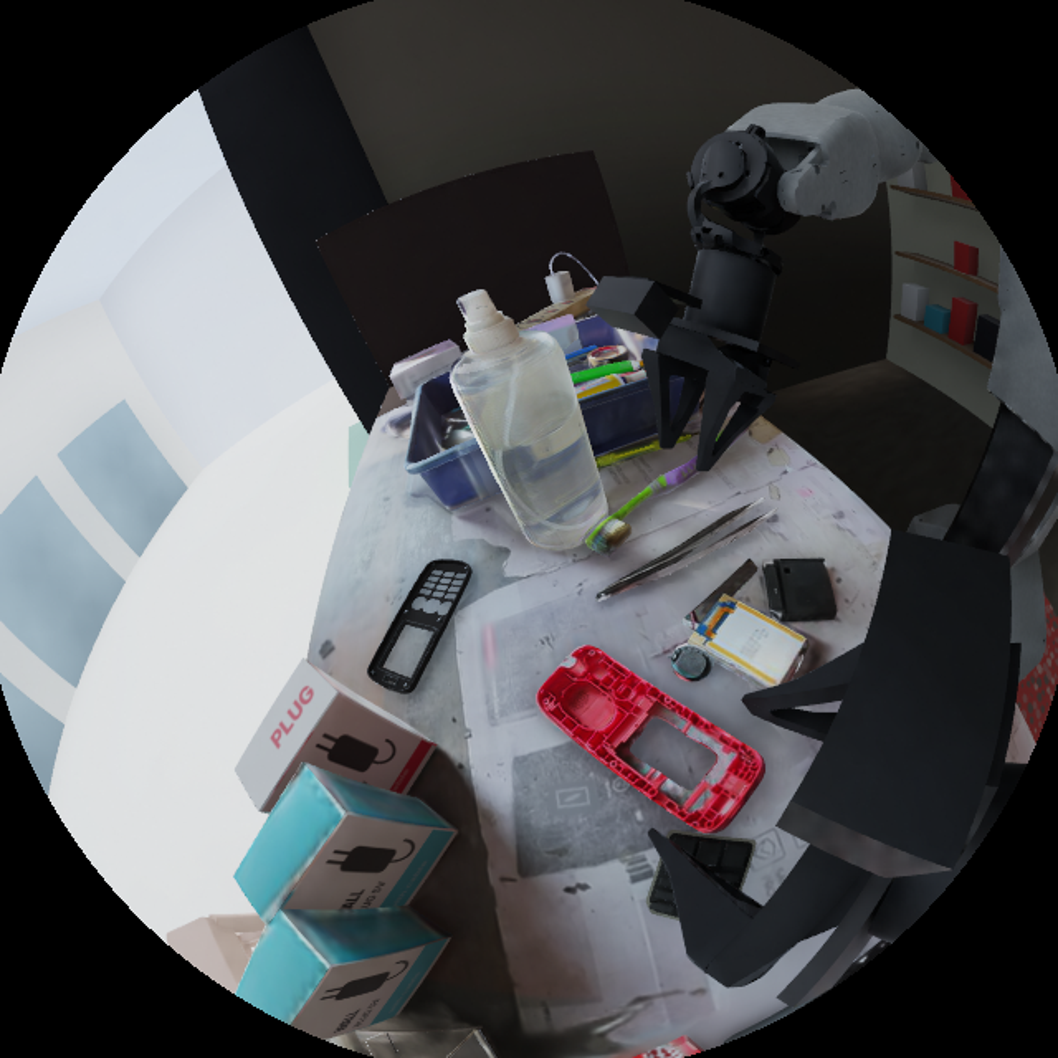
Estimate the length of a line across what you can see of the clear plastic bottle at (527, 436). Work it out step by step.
Actual span ≈ 6.8 cm
Endpoints: (482, 454), (581, 415)
Apparent span = √((581 - 482)² + (454 - 415)²) = 106 px
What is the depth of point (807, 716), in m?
0.118
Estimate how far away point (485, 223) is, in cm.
53.7
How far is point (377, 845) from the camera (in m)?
0.108
